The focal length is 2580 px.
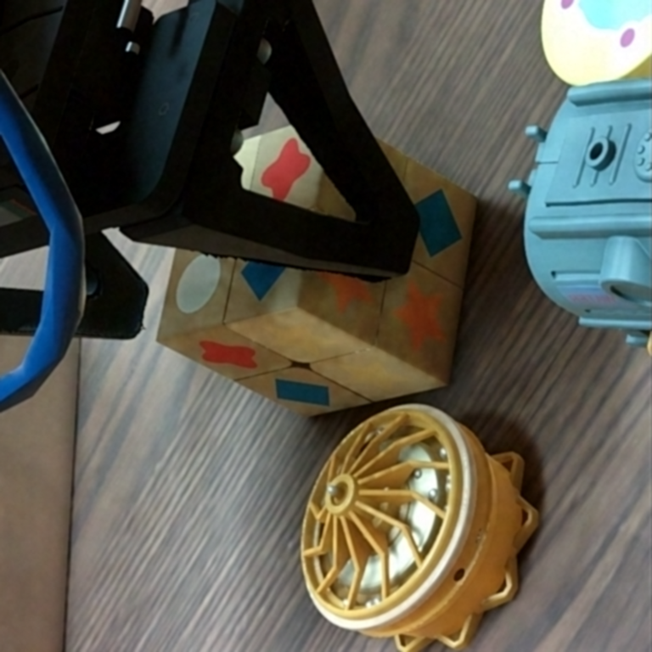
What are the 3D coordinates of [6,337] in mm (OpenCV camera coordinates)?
(-86, 3, 698)

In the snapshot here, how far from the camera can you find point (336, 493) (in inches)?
21.73

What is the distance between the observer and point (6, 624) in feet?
2.15

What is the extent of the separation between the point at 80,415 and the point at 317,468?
0.11 m

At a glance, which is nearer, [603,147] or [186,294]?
[603,147]

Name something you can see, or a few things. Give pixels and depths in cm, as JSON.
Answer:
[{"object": "yellow round toy", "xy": [427, 480], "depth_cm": 55.3}]

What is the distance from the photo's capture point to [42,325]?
1.462ft

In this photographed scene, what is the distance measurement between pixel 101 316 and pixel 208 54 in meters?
0.13

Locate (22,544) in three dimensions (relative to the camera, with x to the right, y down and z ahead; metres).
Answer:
(-0.079, 0.057, 0.671)

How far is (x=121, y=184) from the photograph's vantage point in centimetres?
49.6

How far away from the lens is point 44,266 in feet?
2.46

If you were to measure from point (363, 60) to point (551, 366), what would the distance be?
13.2 centimetres

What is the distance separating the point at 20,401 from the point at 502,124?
190 millimetres

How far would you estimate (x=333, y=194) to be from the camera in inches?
22.88

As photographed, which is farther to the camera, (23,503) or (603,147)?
(23,503)

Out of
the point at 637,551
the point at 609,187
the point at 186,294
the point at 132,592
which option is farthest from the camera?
the point at 132,592

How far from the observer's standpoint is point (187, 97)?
49.3cm

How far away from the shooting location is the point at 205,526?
645 mm
